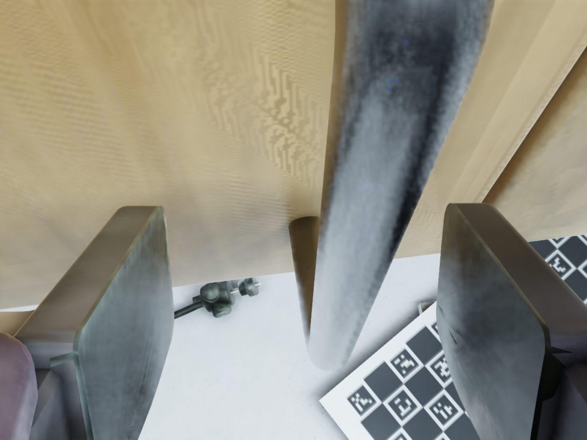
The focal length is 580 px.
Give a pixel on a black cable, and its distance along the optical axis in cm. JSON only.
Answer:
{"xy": [209, 297], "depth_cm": 62.5}

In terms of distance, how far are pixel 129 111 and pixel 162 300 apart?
0.03 meters

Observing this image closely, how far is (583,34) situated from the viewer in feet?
0.27

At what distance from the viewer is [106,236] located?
0.237 ft

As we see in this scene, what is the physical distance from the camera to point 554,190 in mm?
130

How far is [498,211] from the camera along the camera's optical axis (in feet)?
0.26

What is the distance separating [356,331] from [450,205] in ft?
0.07

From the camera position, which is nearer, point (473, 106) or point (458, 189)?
point (473, 106)

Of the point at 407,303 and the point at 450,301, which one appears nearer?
the point at 450,301

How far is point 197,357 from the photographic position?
0.64m

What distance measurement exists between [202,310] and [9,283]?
21.03 inches

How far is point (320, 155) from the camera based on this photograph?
102 mm

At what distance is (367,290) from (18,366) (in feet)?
0.11

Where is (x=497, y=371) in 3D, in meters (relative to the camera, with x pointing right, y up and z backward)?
(0.022, -0.017, -0.064)

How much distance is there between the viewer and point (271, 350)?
2.113 feet

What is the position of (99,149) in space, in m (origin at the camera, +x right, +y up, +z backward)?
(-0.030, 0.011, -0.091)

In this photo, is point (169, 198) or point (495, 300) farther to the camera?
point (169, 198)

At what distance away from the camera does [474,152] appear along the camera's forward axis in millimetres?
109
